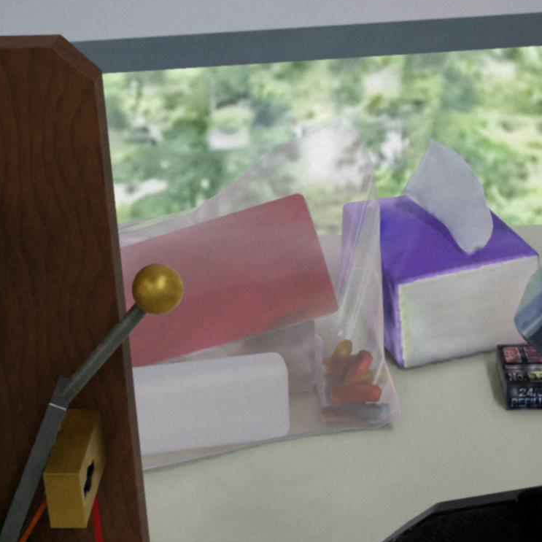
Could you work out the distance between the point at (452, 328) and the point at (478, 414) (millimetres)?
66
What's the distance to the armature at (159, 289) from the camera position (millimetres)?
379
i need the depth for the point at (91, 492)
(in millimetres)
423
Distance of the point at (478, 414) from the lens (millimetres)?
729
